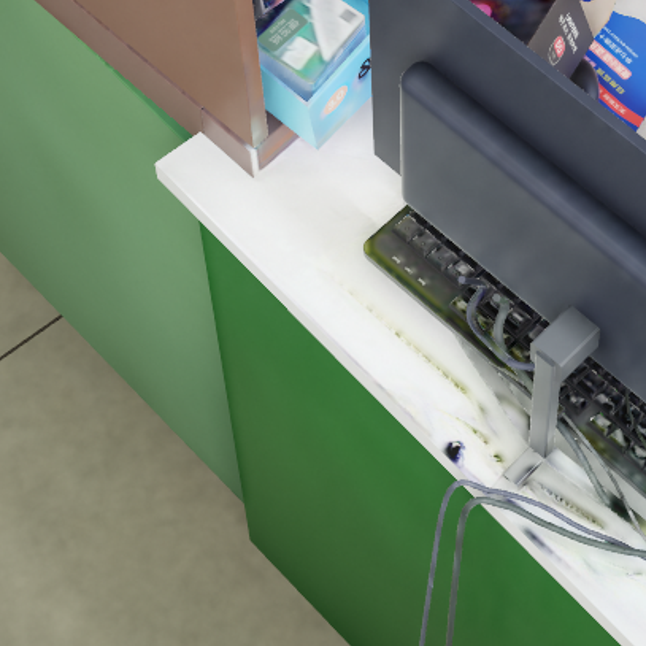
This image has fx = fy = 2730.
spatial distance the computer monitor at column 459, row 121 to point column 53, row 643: 1.18 m
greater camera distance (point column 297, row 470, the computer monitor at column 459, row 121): Point column 297, row 470
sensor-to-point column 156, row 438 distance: 3.04 m
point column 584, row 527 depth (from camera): 2.11 m
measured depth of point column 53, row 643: 2.94 m
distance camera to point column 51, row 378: 3.08 m
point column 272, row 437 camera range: 2.62 m
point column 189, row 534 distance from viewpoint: 2.99 m
